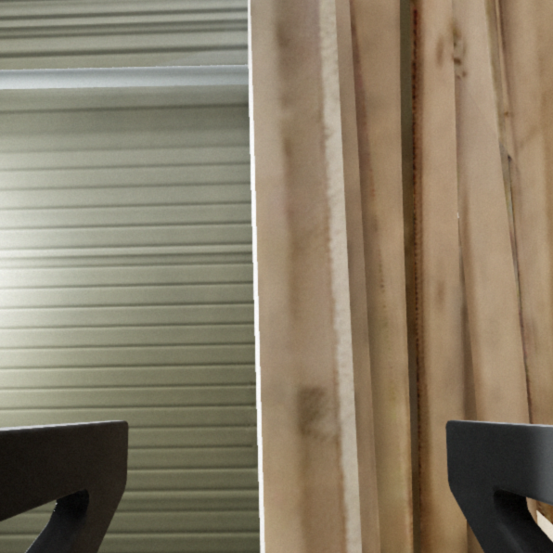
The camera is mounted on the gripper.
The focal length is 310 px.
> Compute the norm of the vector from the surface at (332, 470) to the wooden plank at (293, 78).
0.099 metres
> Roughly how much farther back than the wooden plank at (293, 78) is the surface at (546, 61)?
0.054 metres
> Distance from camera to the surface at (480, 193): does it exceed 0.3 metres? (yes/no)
No
